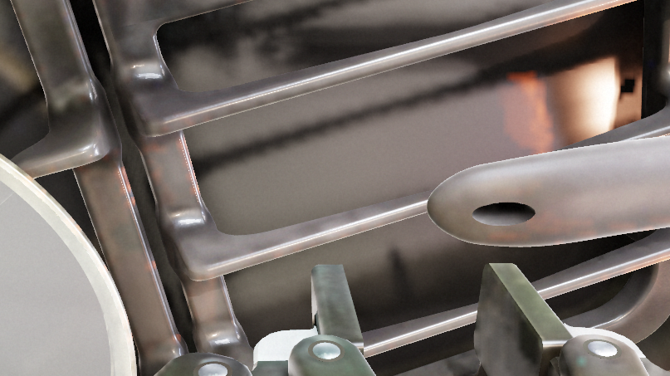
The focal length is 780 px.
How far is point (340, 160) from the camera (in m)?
0.306
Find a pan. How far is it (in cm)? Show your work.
Pixel: (546, 217)
Edges: (558, 150), (572, 242)
Apparent size = sqrt((572 - 558)^2 + (242 - 150)^2) = 93 px
Actual size: about 2.5 cm
Depth = focal length * actual size / apparent size = 780 * 2.5 / 93 = 21.0 cm
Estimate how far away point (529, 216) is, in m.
0.200
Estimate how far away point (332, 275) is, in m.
0.160
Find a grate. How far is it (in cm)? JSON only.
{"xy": [668, 39], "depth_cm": 28.7}
